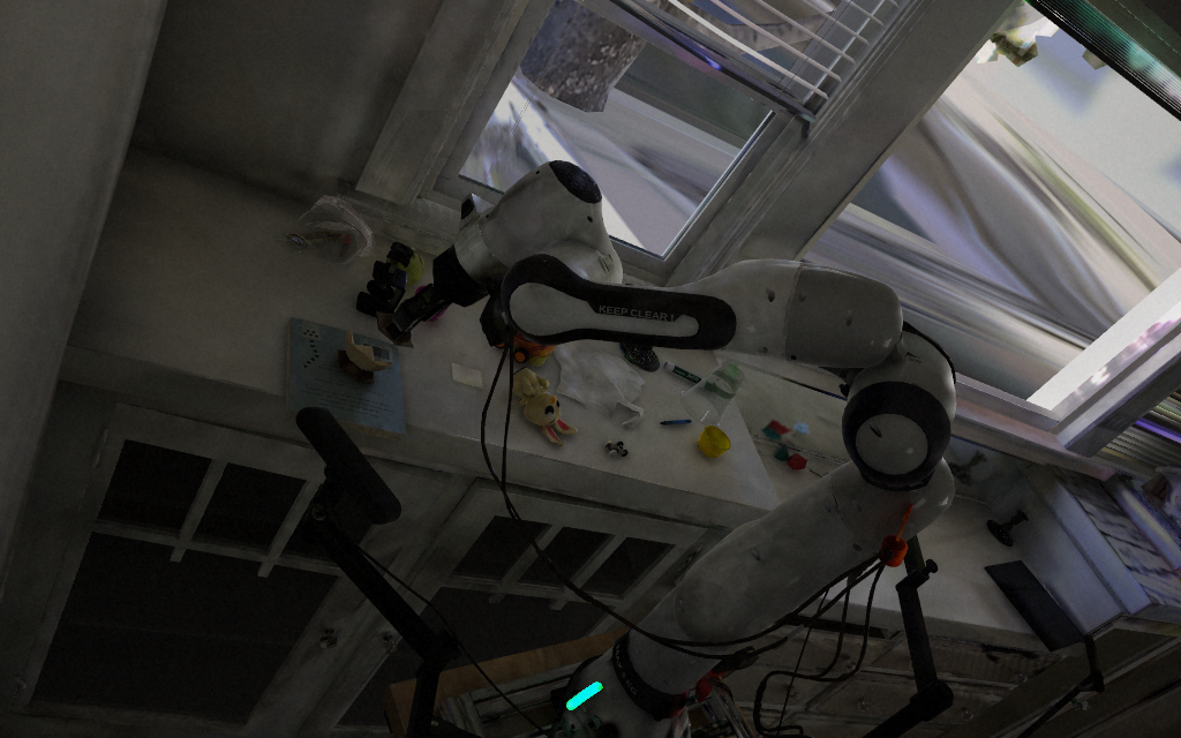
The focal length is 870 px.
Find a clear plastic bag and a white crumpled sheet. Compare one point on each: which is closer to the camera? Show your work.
Clear plastic bag: pixel (348, 241), depth ~ 135.0 cm
White crumpled sheet: pixel (580, 374), depth ~ 154.4 cm
Comparison: 135.0 < 154.4
Closer: clear plastic bag
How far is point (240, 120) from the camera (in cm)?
134.6
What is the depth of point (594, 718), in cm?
122.0
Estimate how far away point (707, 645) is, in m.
1.00
